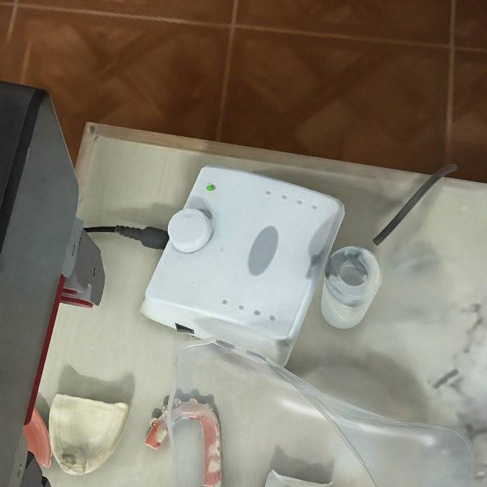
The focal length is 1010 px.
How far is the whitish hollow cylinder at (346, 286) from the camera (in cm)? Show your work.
Real size ≈ 4.0 cm
Endpoints: (323, 284), (377, 290)
Size in pixels = √((377 - 323)² + (290 - 284)²) = 54 px
Distance = focal length · real size / size in pixels = 1010 · 4.0 / 54 = 74.8 cm
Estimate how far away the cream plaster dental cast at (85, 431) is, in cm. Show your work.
Real size ≈ 5.6 cm
Endpoints: (79, 474), (91, 400)
Size in pixels = √((91 - 79)² + (474 - 400)²) = 75 px
Distance = focal length · real size / size in pixels = 1010 · 5.6 / 75 = 75.4 cm
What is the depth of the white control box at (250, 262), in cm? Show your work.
Real size ≈ 11.2 cm
Endpoints: (168, 234), (316, 285)
Size in pixels = √((316 - 168)² + (285 - 234)²) = 157 px
Distance = focal length · real size / size in pixels = 1010 · 11.2 / 157 = 72.1 cm
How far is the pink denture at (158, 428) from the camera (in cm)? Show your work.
Real size ≈ 3.3 cm
Endpoints: (153, 448), (165, 404)
Size in pixels = √((165 - 153)² + (448 - 404)²) = 46 px
Distance = focal length · real size / size in pixels = 1010 · 3.3 / 46 = 72.5 cm
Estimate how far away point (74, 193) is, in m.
0.429
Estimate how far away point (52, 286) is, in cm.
41.9
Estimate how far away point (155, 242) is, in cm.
76.7
